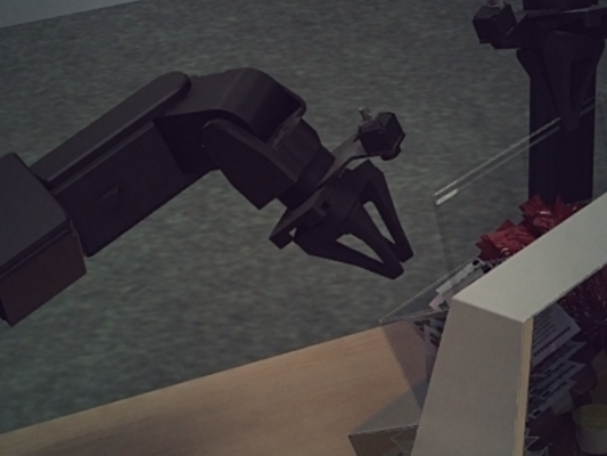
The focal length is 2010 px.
(1) Tell me the distance from the viewpoint to the surface at x=306, y=413.
Solution: 191cm
(2) What is the distance between the surface at x=62, y=165 and the surface at x=114, y=431, measured point to point?
Solution: 40cm
(3) The surface at x=325, y=406 is further than the surface at x=62, y=165 by how much?
Solution: 35cm
(4) Is the surface at x=114, y=431 nearer than 100cm to the camera or not? Write 1 for yes and 0 for no.
Solution: 0
(5) So how far away from us is the surface at x=93, y=180 in this picture?
Solution: 158cm
